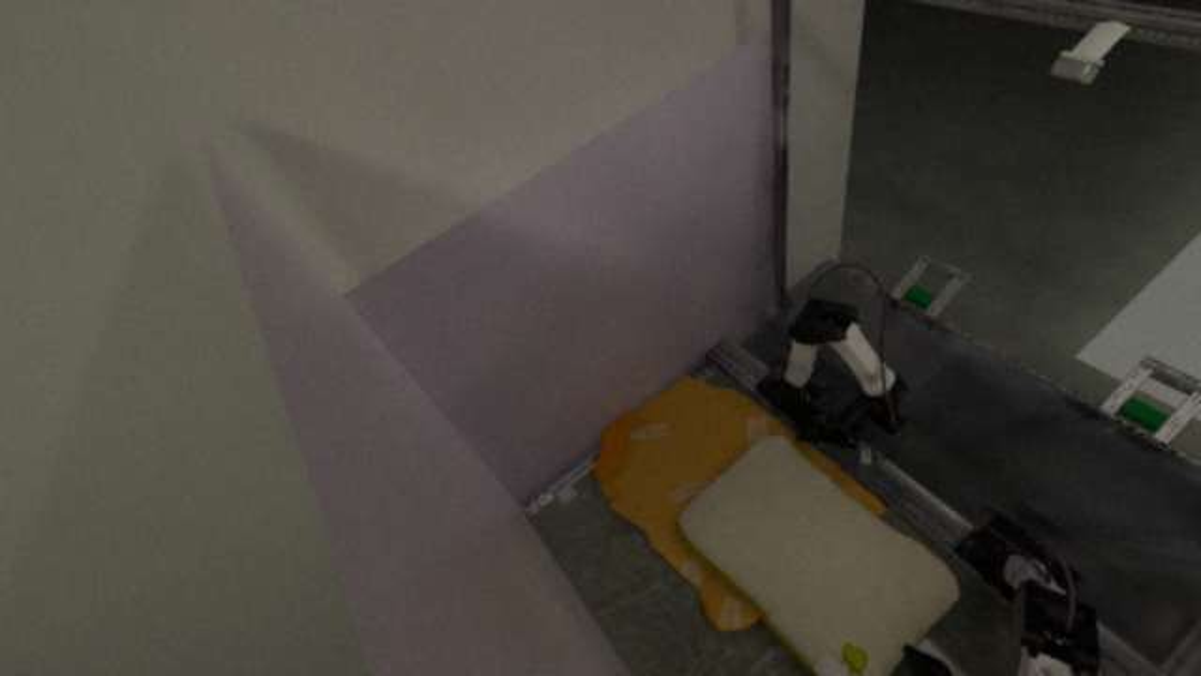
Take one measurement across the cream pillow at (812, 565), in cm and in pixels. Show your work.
Actual size ≈ 34.5 cm
Edges: (762, 616), (868, 509)
Size in the image = √((868 − 762)² + (616 − 509)²) = 151 px
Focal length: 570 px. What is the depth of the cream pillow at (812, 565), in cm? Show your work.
Depth = focal length × actual size / size in the image = 570 × 34.5 / 151 = 130.2 cm
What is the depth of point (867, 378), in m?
1.284
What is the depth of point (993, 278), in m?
2.620
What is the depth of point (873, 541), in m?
1.263
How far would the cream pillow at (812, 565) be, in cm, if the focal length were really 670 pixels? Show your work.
Depth = focal length × actual size / size in the image = 670 × 34.5 / 151 = 153.1 cm
